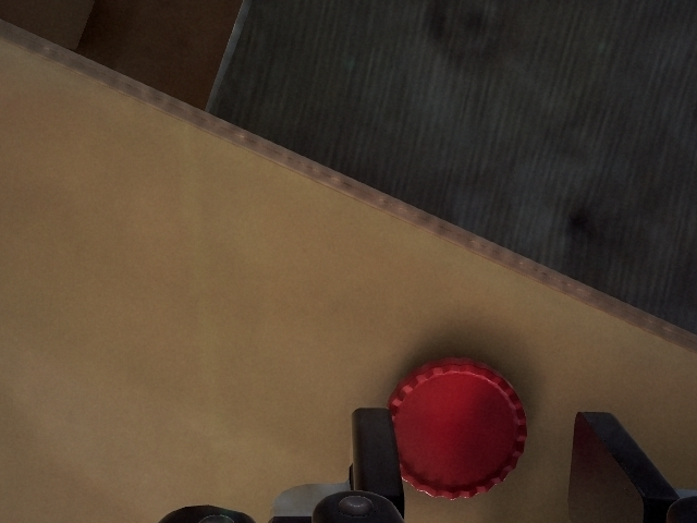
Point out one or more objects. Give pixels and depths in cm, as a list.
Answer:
- red token [438, 405]: 20.2 cm

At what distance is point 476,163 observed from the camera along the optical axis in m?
0.454

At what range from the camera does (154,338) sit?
0.203 m

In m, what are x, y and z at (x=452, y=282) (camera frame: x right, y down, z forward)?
(0.023, 0.005, 0.201)

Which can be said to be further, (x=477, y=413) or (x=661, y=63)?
(x=661, y=63)

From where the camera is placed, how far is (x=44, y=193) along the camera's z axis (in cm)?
19.6

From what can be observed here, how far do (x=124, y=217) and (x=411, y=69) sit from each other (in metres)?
0.283

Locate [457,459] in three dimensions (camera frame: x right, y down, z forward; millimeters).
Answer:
(25, 45, 204)

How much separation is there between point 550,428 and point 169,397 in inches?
3.49

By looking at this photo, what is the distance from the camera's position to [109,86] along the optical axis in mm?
193

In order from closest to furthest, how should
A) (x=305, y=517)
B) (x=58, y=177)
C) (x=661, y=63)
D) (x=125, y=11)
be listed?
(x=305, y=517) → (x=58, y=177) → (x=661, y=63) → (x=125, y=11)

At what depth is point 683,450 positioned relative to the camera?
0.687ft

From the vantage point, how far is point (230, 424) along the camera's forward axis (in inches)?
8.15

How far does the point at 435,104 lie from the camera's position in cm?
45.6

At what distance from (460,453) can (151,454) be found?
71 mm

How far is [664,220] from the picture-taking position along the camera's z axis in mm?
461

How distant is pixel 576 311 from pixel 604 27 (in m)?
0.281
